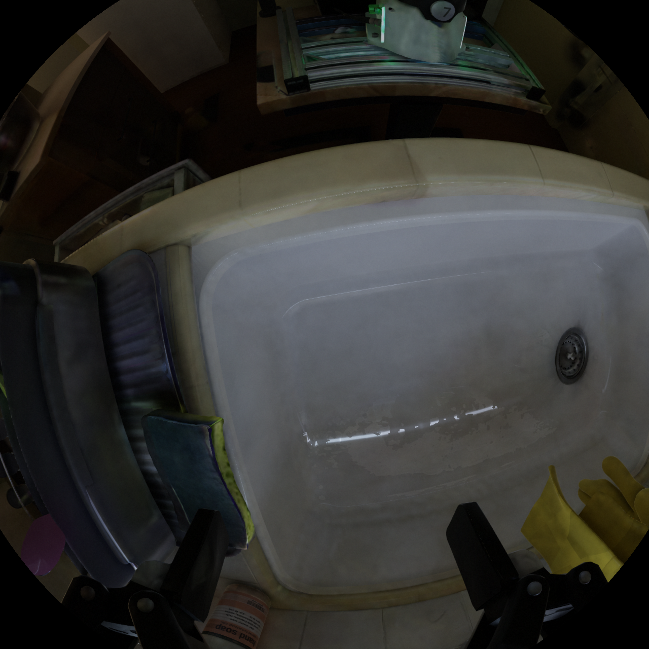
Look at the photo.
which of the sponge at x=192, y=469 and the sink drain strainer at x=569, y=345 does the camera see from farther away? The sink drain strainer
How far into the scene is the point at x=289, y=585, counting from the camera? About 245mm
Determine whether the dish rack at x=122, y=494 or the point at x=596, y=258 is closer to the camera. The dish rack at x=122, y=494
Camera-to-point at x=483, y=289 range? About 366mm
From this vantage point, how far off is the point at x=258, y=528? About 247mm
